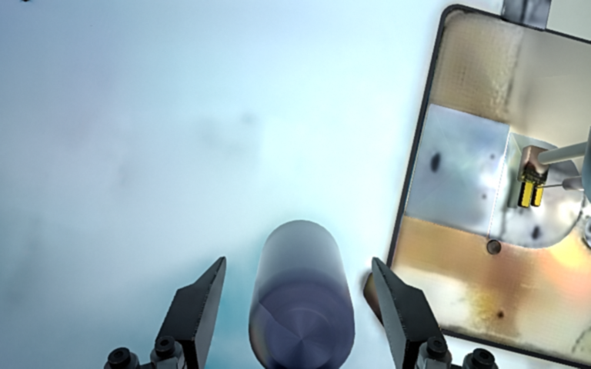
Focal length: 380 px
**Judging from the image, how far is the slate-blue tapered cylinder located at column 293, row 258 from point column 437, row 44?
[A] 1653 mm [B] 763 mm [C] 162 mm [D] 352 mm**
C

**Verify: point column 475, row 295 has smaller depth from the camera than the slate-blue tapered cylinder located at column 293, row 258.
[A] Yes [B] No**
B

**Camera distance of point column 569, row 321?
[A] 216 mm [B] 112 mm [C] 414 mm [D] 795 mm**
A

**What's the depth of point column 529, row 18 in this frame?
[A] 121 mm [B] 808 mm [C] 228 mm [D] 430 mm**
C

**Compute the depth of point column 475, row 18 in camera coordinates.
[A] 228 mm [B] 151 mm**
A

